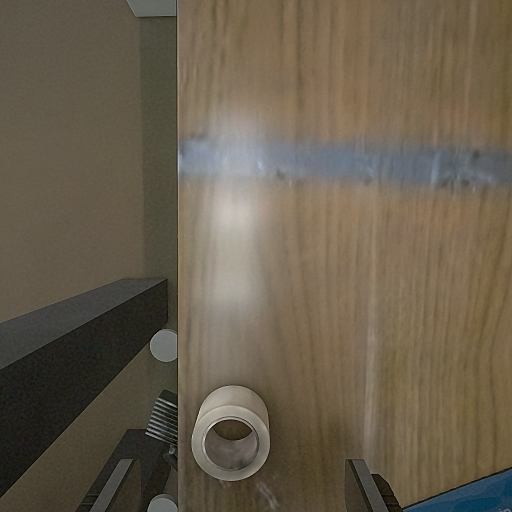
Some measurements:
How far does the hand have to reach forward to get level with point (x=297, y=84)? 0.045 metres
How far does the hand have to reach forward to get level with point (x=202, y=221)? 0.045 metres
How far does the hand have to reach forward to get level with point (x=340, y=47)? 0.045 metres
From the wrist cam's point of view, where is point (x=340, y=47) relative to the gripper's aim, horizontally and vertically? Right 0.050 metres and up 0.200 metres
